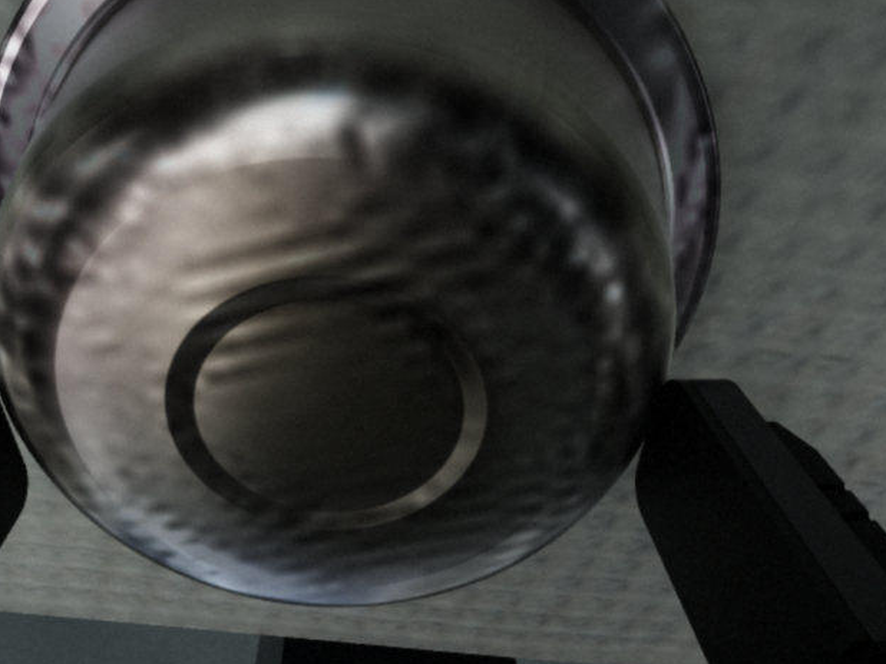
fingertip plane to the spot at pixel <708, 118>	3.2cm.
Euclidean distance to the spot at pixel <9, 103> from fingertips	6.9cm.
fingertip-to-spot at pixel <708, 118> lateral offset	Right 5.8cm.
